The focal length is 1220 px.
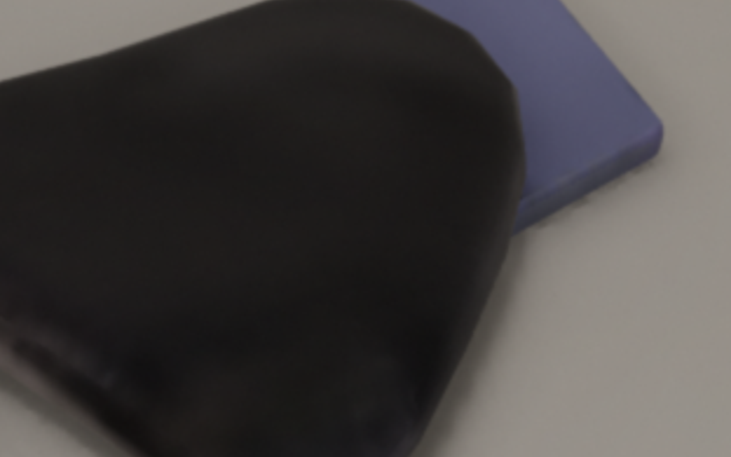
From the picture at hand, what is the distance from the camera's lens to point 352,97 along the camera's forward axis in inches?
6.92

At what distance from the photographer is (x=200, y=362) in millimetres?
138

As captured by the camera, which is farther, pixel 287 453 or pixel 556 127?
pixel 556 127

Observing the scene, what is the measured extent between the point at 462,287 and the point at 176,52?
0.059m

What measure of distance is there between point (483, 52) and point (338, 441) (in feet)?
0.278

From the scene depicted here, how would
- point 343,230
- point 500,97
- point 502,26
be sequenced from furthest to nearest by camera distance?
point 502,26 > point 500,97 > point 343,230

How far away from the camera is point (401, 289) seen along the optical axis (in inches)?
5.95

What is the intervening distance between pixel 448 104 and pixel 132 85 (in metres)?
0.046

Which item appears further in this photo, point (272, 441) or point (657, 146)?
point (657, 146)

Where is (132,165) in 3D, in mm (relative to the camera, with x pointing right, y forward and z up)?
(-31, 159, 8)

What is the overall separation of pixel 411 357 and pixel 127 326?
1.33 inches

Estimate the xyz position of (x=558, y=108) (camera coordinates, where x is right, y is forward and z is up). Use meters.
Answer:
(0.031, 0.204, 0.019)

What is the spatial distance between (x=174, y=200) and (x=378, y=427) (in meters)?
0.040

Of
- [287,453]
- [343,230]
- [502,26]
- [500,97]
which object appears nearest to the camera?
[287,453]

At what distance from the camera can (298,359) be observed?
0.139 metres

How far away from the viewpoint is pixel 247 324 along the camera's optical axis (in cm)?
14.1

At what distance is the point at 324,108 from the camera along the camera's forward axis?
173 millimetres

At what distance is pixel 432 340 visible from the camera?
149 millimetres

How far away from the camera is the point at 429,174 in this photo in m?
0.167

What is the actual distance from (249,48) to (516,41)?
57 millimetres

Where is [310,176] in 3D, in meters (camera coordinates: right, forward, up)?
(-0.007, 0.161, 0.007)

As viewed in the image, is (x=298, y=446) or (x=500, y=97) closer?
(x=298, y=446)

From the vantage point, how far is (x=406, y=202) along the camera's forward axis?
16.2 centimetres
